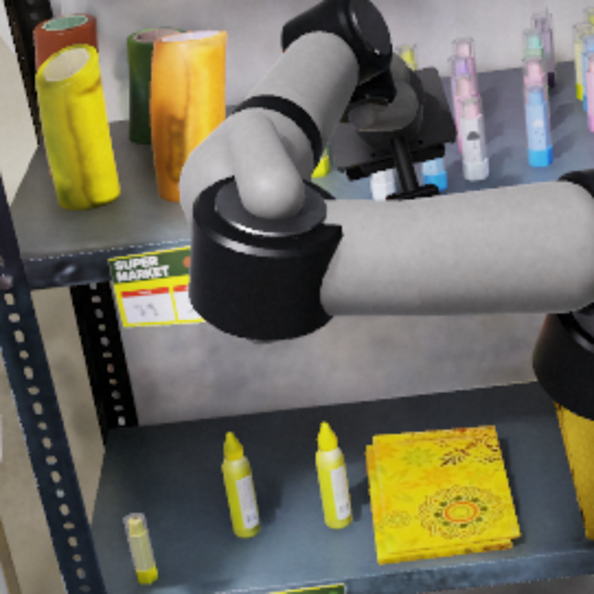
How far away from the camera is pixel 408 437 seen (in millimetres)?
1798

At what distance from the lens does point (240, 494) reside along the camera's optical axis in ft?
5.551

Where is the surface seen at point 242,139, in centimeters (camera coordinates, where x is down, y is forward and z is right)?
(-9.1, 94.3, -3.1)

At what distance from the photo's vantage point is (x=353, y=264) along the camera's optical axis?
2.978 feet

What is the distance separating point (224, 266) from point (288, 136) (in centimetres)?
13.2

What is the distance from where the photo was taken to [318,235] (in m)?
0.900

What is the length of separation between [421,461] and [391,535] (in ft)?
0.425

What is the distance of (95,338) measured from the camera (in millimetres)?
1933

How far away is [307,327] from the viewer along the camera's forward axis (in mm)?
921

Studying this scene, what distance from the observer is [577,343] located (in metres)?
1.022

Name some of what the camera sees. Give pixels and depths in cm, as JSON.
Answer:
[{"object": "yellow glue bottle", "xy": [327, 472], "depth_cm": 167.7}, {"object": "yellow cylinder", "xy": [75, 112], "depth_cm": 152.4}]

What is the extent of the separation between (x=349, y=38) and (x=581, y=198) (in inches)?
10.06

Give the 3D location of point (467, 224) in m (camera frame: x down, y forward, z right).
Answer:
(-0.041, 0.923, 0.098)

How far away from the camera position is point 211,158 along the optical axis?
0.965m
